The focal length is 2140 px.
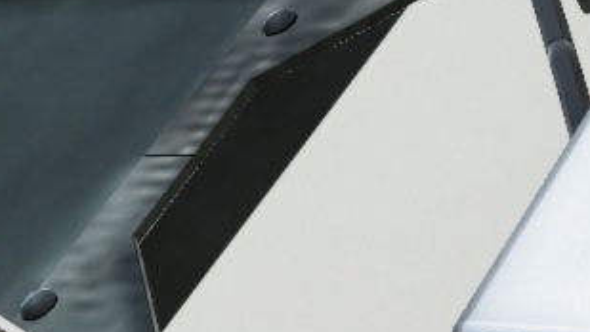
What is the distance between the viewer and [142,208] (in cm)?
43.5

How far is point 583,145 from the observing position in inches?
10.35

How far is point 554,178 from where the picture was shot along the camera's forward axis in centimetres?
26.0

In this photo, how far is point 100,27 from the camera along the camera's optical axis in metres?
0.519

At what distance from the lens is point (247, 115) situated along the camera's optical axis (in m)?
0.468

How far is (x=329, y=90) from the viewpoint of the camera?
48.8cm

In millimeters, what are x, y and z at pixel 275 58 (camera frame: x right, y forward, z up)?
(-4, 459, 23)

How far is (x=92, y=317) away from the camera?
412 mm

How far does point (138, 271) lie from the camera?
417 millimetres

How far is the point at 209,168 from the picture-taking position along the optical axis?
459 mm
